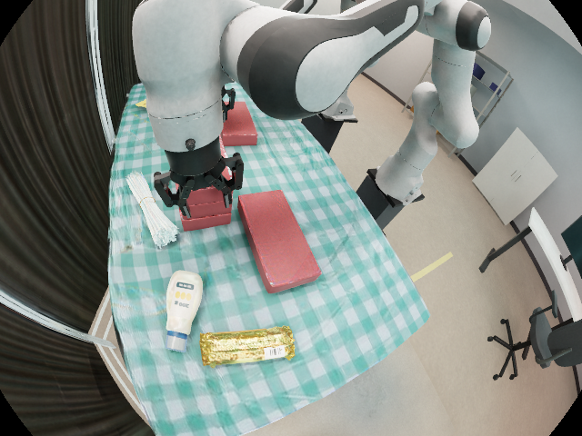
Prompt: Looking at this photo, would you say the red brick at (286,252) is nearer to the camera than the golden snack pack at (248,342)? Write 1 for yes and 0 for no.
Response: 0

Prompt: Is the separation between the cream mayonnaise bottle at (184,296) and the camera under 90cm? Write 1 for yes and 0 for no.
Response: 1

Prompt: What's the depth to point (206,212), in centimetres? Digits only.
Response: 47.0

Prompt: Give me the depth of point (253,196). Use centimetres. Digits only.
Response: 54.5

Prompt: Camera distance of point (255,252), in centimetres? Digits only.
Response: 47.5

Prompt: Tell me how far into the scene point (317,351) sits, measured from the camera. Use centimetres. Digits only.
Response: 41.6

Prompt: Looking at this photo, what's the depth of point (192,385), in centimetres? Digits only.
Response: 31.5

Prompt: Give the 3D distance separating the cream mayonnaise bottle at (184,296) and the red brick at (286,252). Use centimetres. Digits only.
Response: 22.5

